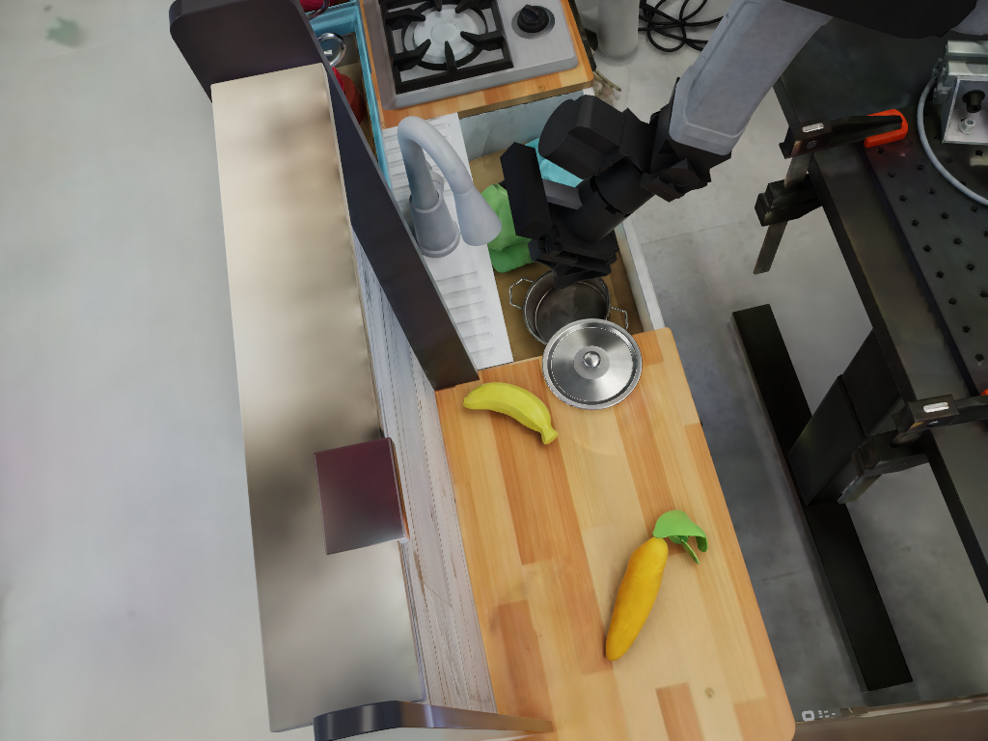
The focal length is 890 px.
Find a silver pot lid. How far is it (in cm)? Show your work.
Location: (582, 365)
Endpoints: (542, 364), (642, 364)
Span in the image = 642 - 542 = 100 px
Physical span ≈ 9.9 cm
Distance from the camera = focal length * physical span / span in the image = 890 * 9.9 / 100 = 88.1 cm
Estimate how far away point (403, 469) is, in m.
0.625
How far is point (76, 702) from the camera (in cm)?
138.5
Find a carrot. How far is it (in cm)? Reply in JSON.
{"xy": [635, 616], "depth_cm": 76.3}
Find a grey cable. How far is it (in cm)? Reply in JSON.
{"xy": [931, 153], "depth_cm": 76.1}
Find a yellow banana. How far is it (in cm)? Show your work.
Location: (531, 416)
Endpoints: (474, 388), (550, 423)
Span in the image = sqrt((550 - 474)^2 + (423 - 388)^2) = 84 px
Physical span ≈ 8.2 cm
Distance from the camera = focal length * physical span / span in the image = 890 * 8.2 / 84 = 86.9 cm
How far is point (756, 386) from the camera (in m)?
1.428
